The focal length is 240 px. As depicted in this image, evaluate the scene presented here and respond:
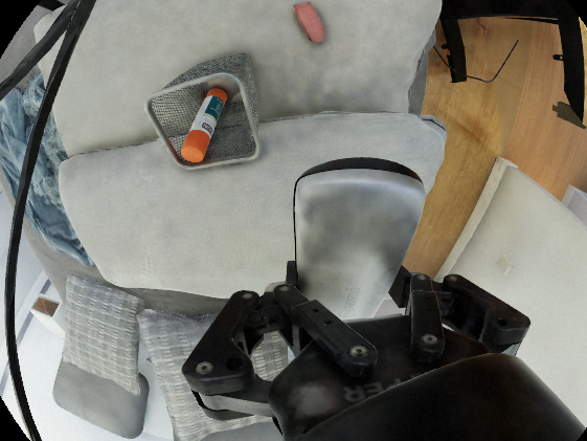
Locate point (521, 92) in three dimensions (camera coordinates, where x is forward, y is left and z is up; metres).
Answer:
(0.781, -1.302, 0.760)

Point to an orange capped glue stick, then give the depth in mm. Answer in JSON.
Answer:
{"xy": [205, 114], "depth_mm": 241}

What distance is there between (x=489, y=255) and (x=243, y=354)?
1.602m

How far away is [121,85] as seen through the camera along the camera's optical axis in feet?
0.768

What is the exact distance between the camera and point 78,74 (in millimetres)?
211

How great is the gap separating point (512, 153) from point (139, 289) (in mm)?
2110

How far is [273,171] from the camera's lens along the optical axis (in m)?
0.240

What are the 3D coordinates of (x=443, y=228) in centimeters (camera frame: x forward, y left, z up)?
(134.4, -97.2, -4.9)

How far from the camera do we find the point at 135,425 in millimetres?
614

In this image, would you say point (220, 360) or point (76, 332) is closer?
point (220, 360)

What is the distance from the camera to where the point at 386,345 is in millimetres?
73

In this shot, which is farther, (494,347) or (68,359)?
(68,359)

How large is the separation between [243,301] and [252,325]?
1.5 cm

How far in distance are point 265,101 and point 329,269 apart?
9.97 inches

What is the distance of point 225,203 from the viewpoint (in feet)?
0.825

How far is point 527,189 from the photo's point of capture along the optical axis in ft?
2.671

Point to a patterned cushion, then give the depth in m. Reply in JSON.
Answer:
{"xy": [89, 304], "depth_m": 0.684}

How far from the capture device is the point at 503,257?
0.978 m

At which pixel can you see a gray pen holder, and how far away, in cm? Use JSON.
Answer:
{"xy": [227, 80], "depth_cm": 25.9}

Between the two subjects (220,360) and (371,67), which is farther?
(371,67)
